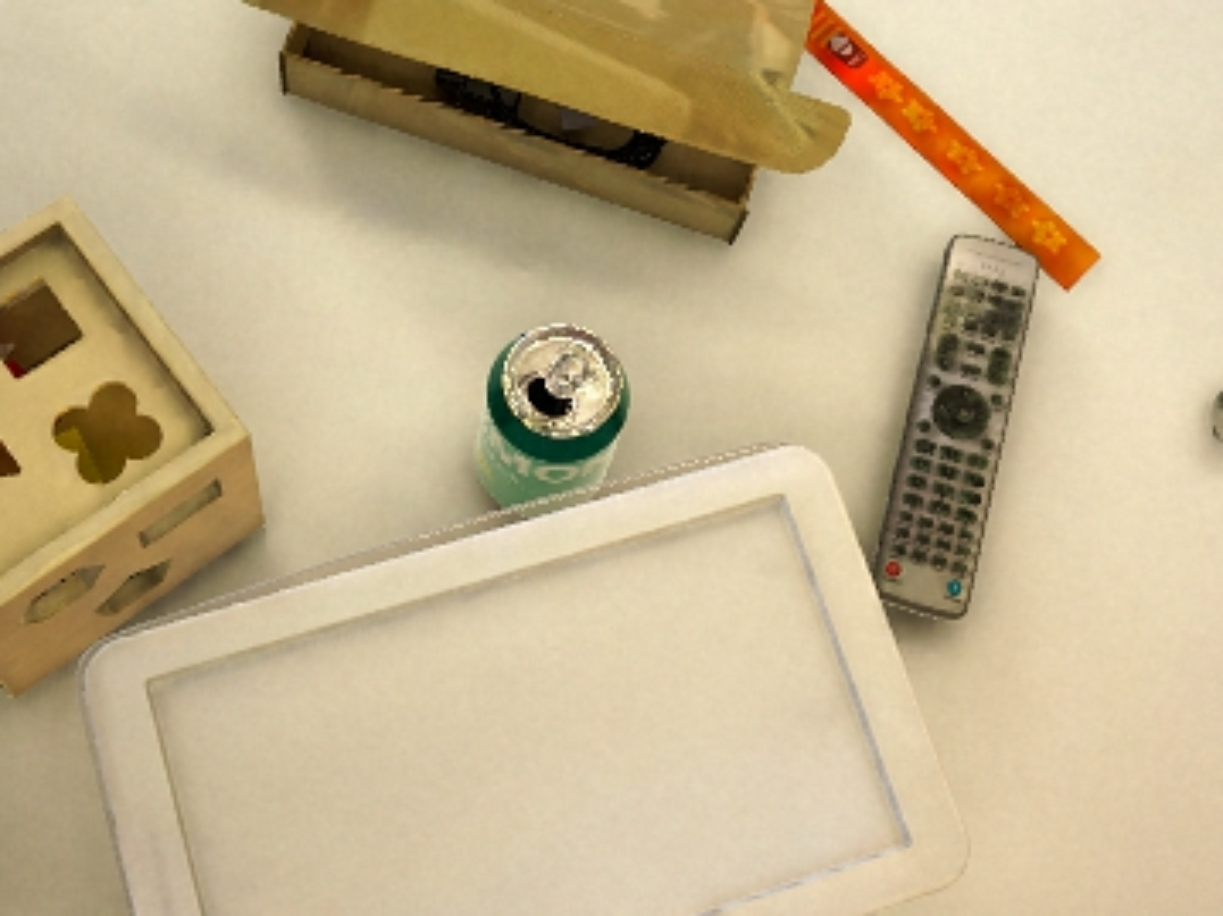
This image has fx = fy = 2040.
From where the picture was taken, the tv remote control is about 1047 millimetres away.
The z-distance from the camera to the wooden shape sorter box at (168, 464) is 857 millimetres.
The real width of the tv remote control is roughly 51 millimetres.
